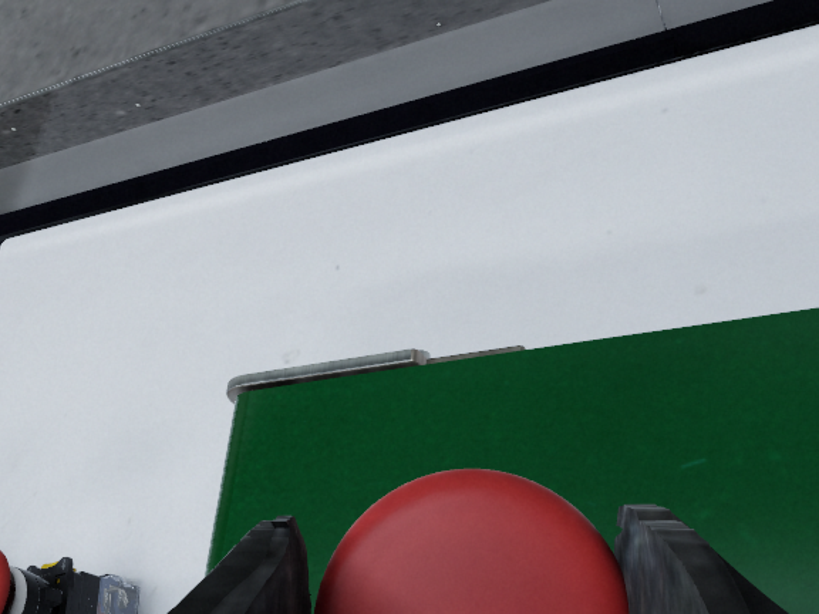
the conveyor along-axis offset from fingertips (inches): 7.3
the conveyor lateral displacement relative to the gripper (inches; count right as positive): -3.0
